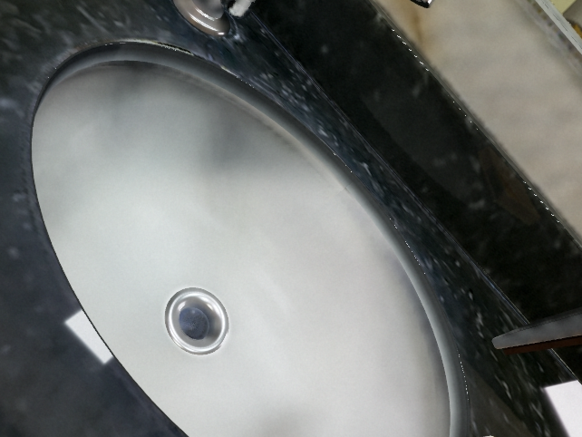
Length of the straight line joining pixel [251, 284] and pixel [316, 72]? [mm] approx. 211 millimetres
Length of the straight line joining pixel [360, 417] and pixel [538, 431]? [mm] approx. 138 millimetres
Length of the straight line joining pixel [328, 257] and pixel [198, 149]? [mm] approx. 157 millimetres
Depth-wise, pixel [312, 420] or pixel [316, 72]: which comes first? pixel [312, 420]
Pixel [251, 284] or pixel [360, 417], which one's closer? pixel [360, 417]
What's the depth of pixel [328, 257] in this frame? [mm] approx. 381 millimetres
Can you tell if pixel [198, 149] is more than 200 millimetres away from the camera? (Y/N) Y
